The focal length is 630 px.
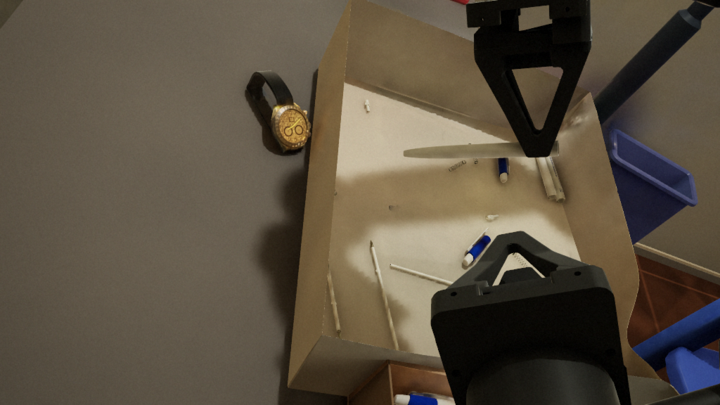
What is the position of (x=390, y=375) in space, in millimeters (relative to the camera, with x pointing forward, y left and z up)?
(423, -21, -117)

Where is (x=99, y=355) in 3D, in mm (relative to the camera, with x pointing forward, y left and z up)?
(413, 172, -101)

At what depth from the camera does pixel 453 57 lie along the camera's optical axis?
704 millimetres

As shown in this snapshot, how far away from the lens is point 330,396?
1.524 ft

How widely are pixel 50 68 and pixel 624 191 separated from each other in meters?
1.433

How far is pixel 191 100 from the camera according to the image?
0.592 m

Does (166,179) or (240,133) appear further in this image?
(240,133)

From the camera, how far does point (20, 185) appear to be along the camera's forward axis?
465 mm

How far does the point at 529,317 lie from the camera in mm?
225

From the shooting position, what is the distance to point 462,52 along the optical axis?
700 mm

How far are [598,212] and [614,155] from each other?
0.959 m

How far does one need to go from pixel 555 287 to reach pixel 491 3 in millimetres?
189

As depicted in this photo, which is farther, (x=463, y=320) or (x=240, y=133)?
(x=240, y=133)

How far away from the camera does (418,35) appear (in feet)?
2.242

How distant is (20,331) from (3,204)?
0.334 ft

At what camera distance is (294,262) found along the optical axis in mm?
526
